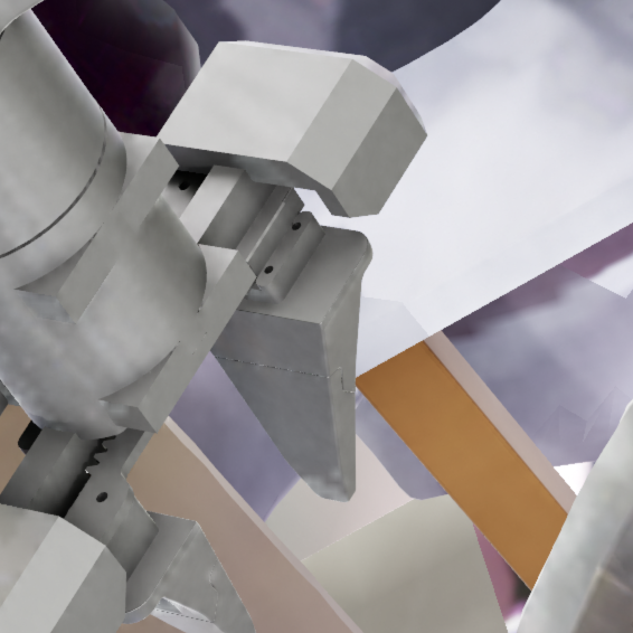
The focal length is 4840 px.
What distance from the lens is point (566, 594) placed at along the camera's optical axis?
164.8 cm

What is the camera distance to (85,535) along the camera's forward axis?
44.24 inches

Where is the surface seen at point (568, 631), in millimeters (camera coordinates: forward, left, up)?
(1630, -85, -106)

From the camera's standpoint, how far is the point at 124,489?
3.738 ft

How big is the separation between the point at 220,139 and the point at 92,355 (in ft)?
0.274

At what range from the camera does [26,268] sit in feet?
3.634

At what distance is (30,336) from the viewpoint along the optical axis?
3.684ft

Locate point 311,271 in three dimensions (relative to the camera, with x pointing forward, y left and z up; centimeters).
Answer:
(118.9, 0.1, 1.1)

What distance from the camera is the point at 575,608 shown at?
64.22 inches

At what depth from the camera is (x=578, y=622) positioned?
5.324 feet

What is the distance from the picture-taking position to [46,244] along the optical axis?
110.5 centimetres

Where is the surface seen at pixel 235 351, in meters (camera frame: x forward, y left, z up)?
(1.206, 0.020, -0.009)

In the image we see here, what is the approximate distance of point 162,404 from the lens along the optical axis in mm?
1136
